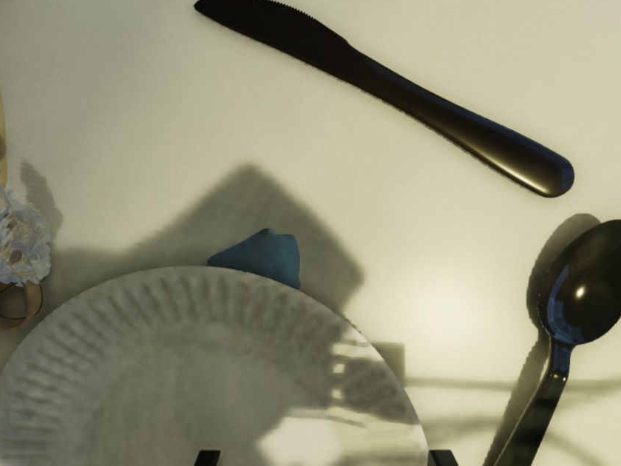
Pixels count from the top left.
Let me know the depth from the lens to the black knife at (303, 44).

6.8 inches

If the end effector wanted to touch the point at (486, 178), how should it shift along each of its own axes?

Right by 3.0 inches, up by 3.6 inches, forward by 2.9 inches

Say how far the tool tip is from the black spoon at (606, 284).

5.8 inches

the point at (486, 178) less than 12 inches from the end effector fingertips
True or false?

True

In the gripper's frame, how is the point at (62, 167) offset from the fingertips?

Left by 5.0 inches, up by 3.9 inches, forward by 3.4 inches

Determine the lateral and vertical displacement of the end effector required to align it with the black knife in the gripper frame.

Left by 0.3 inches, up by 6.0 inches

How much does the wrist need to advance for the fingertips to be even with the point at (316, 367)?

2.2 inches

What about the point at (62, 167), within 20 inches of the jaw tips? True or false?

True

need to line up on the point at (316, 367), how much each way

Left by 0.1 inches, up by 0.2 inches

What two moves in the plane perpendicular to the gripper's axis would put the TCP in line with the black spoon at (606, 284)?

Right by 5.1 inches, up by 1.8 inches

